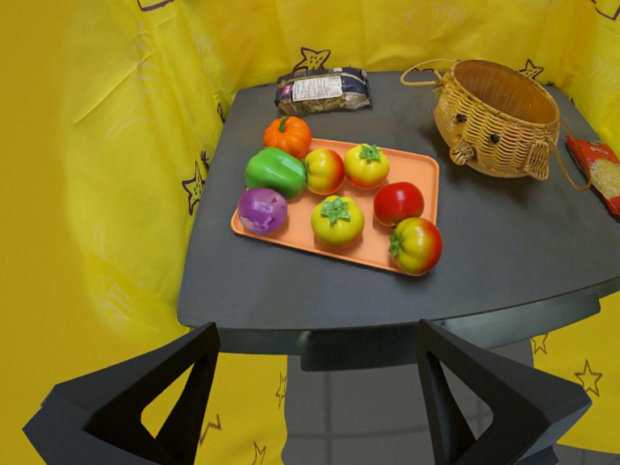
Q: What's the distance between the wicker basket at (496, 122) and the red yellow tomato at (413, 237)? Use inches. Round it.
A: 8in
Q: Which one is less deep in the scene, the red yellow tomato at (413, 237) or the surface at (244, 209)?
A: The red yellow tomato at (413, 237)
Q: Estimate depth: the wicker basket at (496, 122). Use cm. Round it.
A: 29cm
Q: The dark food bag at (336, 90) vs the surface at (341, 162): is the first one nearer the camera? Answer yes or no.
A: No
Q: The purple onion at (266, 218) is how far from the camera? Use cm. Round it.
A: 37cm
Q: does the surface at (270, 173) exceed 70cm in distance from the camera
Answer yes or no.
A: No
